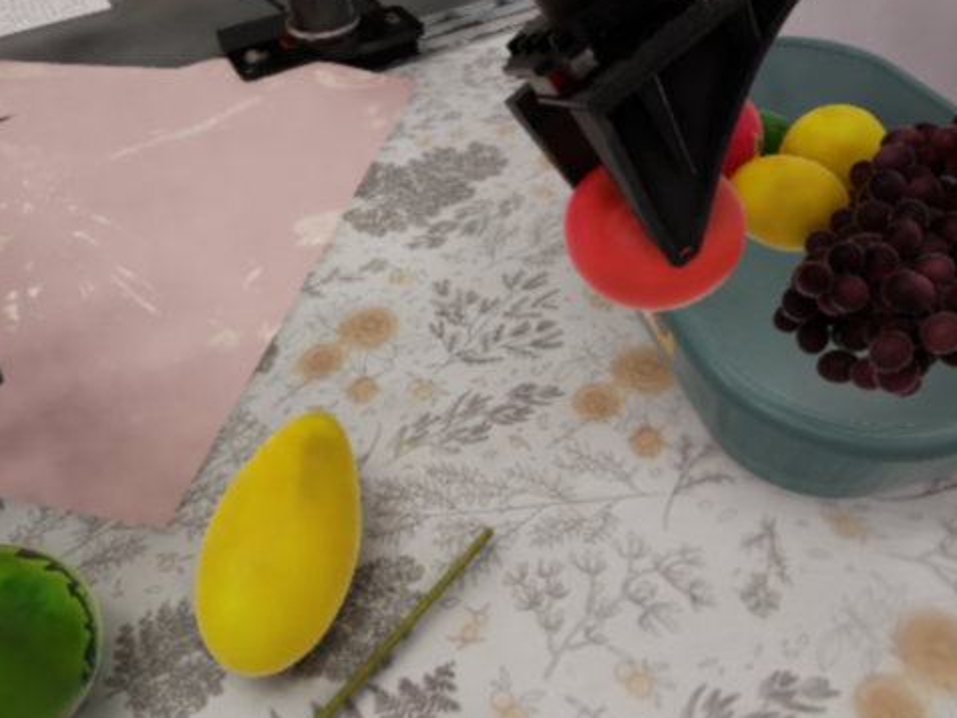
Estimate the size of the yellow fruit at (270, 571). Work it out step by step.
Real size: about 11.6 cm
Edge pixels: (223, 667), (342, 428)
Size in the image = sqrt((342 - 223)^2 + (667 - 428)^2) = 267 px
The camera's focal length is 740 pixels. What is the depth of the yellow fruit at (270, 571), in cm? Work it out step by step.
Depth = focal length * real size / size in the image = 740 * 11.6 / 267 = 32.1 cm
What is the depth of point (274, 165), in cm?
64.2
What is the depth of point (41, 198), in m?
0.63
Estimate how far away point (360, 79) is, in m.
0.73
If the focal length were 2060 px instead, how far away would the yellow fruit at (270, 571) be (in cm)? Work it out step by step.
Depth = focal length * real size / size in the image = 2060 * 11.6 / 267 = 89.5 cm
